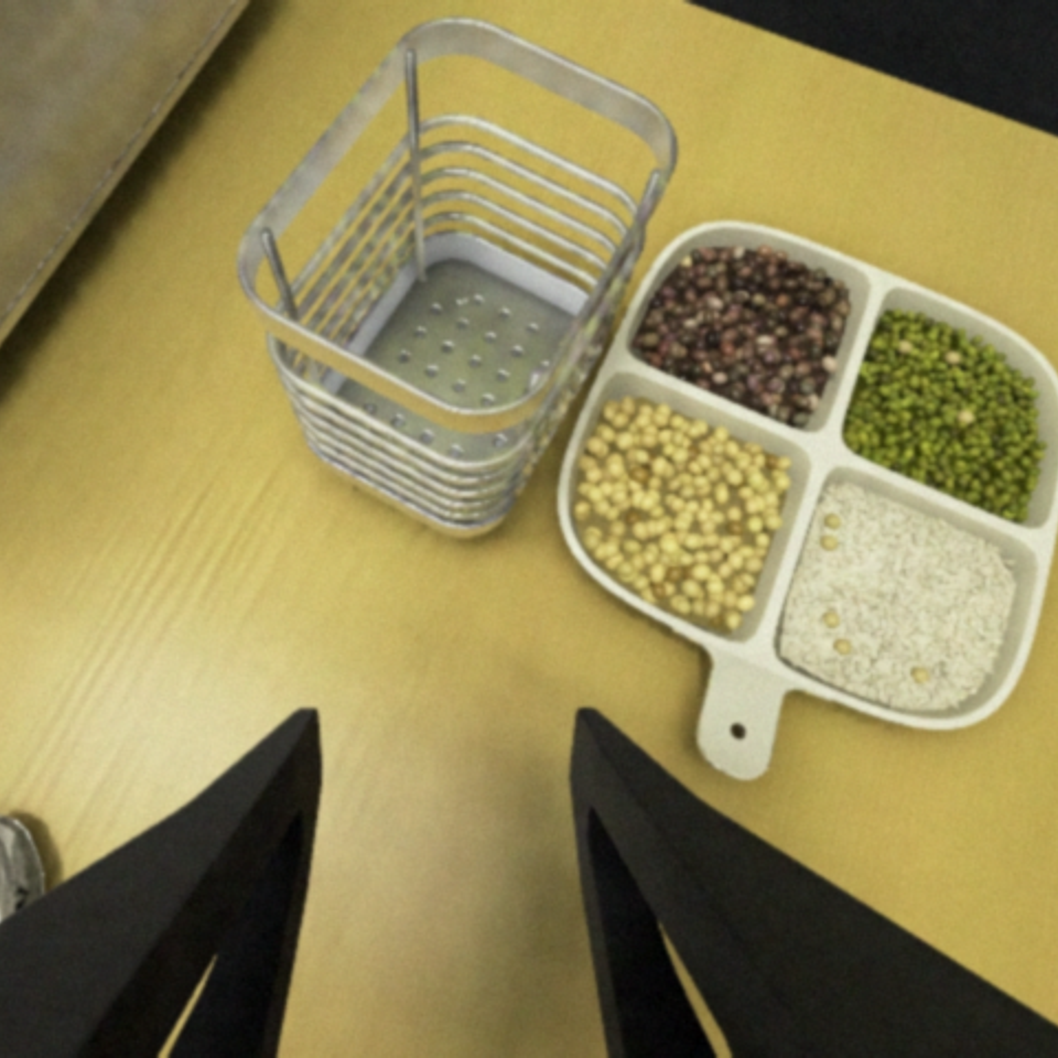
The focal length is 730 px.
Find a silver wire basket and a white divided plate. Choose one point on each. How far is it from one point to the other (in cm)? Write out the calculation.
Silver wire basket: pixel (430, 382), depth ≈ 25.6 cm
White divided plate: pixel (818, 446), depth ≈ 25.1 cm
Offset in the image plane ≈ 13.6 cm
Depth offset = 25.6 - 25.1 = 0.5 cm
Distance = √(offset in the image plane² + depth offset²) = √(13.6² + 0.5²) = 13.6 cm
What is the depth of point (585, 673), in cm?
24.2
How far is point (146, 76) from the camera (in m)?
0.26
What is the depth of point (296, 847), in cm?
9.9
